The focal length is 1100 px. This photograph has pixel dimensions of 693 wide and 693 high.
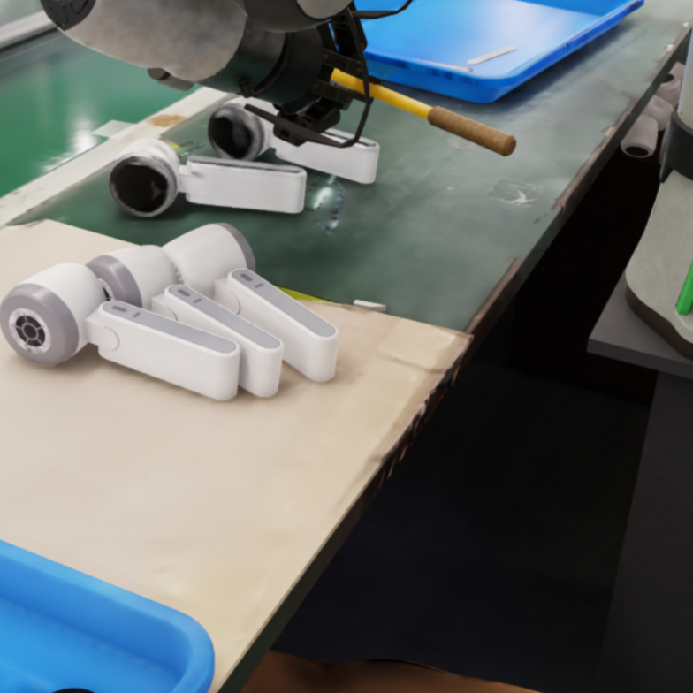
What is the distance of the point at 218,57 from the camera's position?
767mm

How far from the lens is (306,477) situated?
0.679 metres

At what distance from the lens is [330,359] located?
75.3cm

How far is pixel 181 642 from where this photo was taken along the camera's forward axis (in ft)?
1.761

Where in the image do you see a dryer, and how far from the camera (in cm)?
(125, 332), 74.5 cm

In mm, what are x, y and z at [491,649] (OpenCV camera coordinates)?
(203, 424, 1563)

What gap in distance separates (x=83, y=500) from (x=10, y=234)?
356 millimetres

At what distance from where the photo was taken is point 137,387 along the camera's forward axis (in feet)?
2.471

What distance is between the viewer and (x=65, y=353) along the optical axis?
0.752 m

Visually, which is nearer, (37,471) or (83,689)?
(83,689)

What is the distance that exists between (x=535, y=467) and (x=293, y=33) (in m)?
1.216

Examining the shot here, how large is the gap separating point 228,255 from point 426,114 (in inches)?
9.86

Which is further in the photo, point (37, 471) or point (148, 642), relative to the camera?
point (37, 471)

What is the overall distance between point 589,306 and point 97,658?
5.170ft

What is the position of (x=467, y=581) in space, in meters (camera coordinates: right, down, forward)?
(0.182, 0.352, 1.672)

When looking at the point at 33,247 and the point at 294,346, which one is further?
the point at 33,247

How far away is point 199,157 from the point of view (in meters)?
0.974

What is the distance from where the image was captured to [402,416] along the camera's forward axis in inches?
28.86
